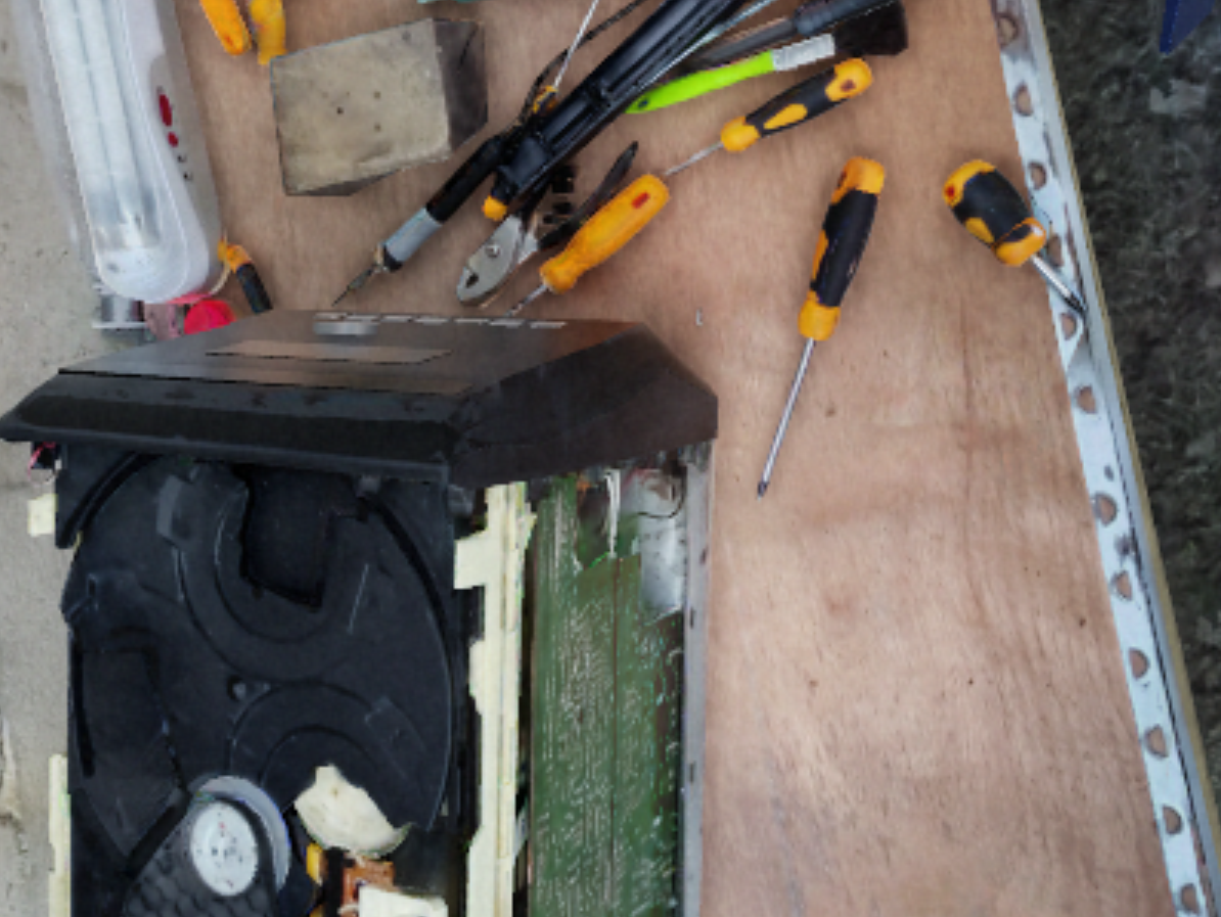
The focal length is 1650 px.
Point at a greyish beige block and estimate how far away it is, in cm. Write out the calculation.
Pixel: (378, 115)
Edges: (276, 134), (487, 81)
Span in the image = sqrt((487 - 276)^2 + (134 - 81)^2) = 218 px
Real span ≈ 13.6 cm
Distance = focal length * real span / span in the image = 1650 * 13.6 / 218 = 102.9 cm
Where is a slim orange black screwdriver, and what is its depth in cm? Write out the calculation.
Pixel: (811, 105)
Edges: (662, 172), (867, 69)
Span in the image = sqrt((867 - 662)^2 + (172 - 69)^2) = 229 px
Real span ≈ 13.2 cm
Distance = focal length * real span / span in the image = 1650 * 13.2 / 229 = 95.1 cm
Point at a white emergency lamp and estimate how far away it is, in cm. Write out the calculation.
Pixel: (151, 121)
Edges: (61, 102), (190, 74)
Span in the image = sqrt((190 - 61)^2 + (102 - 74)^2) = 132 px
Real span ≈ 9.3 cm
Distance = focal length * real span / span in the image = 1650 * 9.3 / 132 = 116.3 cm
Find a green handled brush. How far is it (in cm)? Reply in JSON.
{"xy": [866, 29], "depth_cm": 90.1}
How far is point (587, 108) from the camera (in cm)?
98.2
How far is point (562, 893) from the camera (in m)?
0.826
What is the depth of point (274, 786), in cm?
79.0
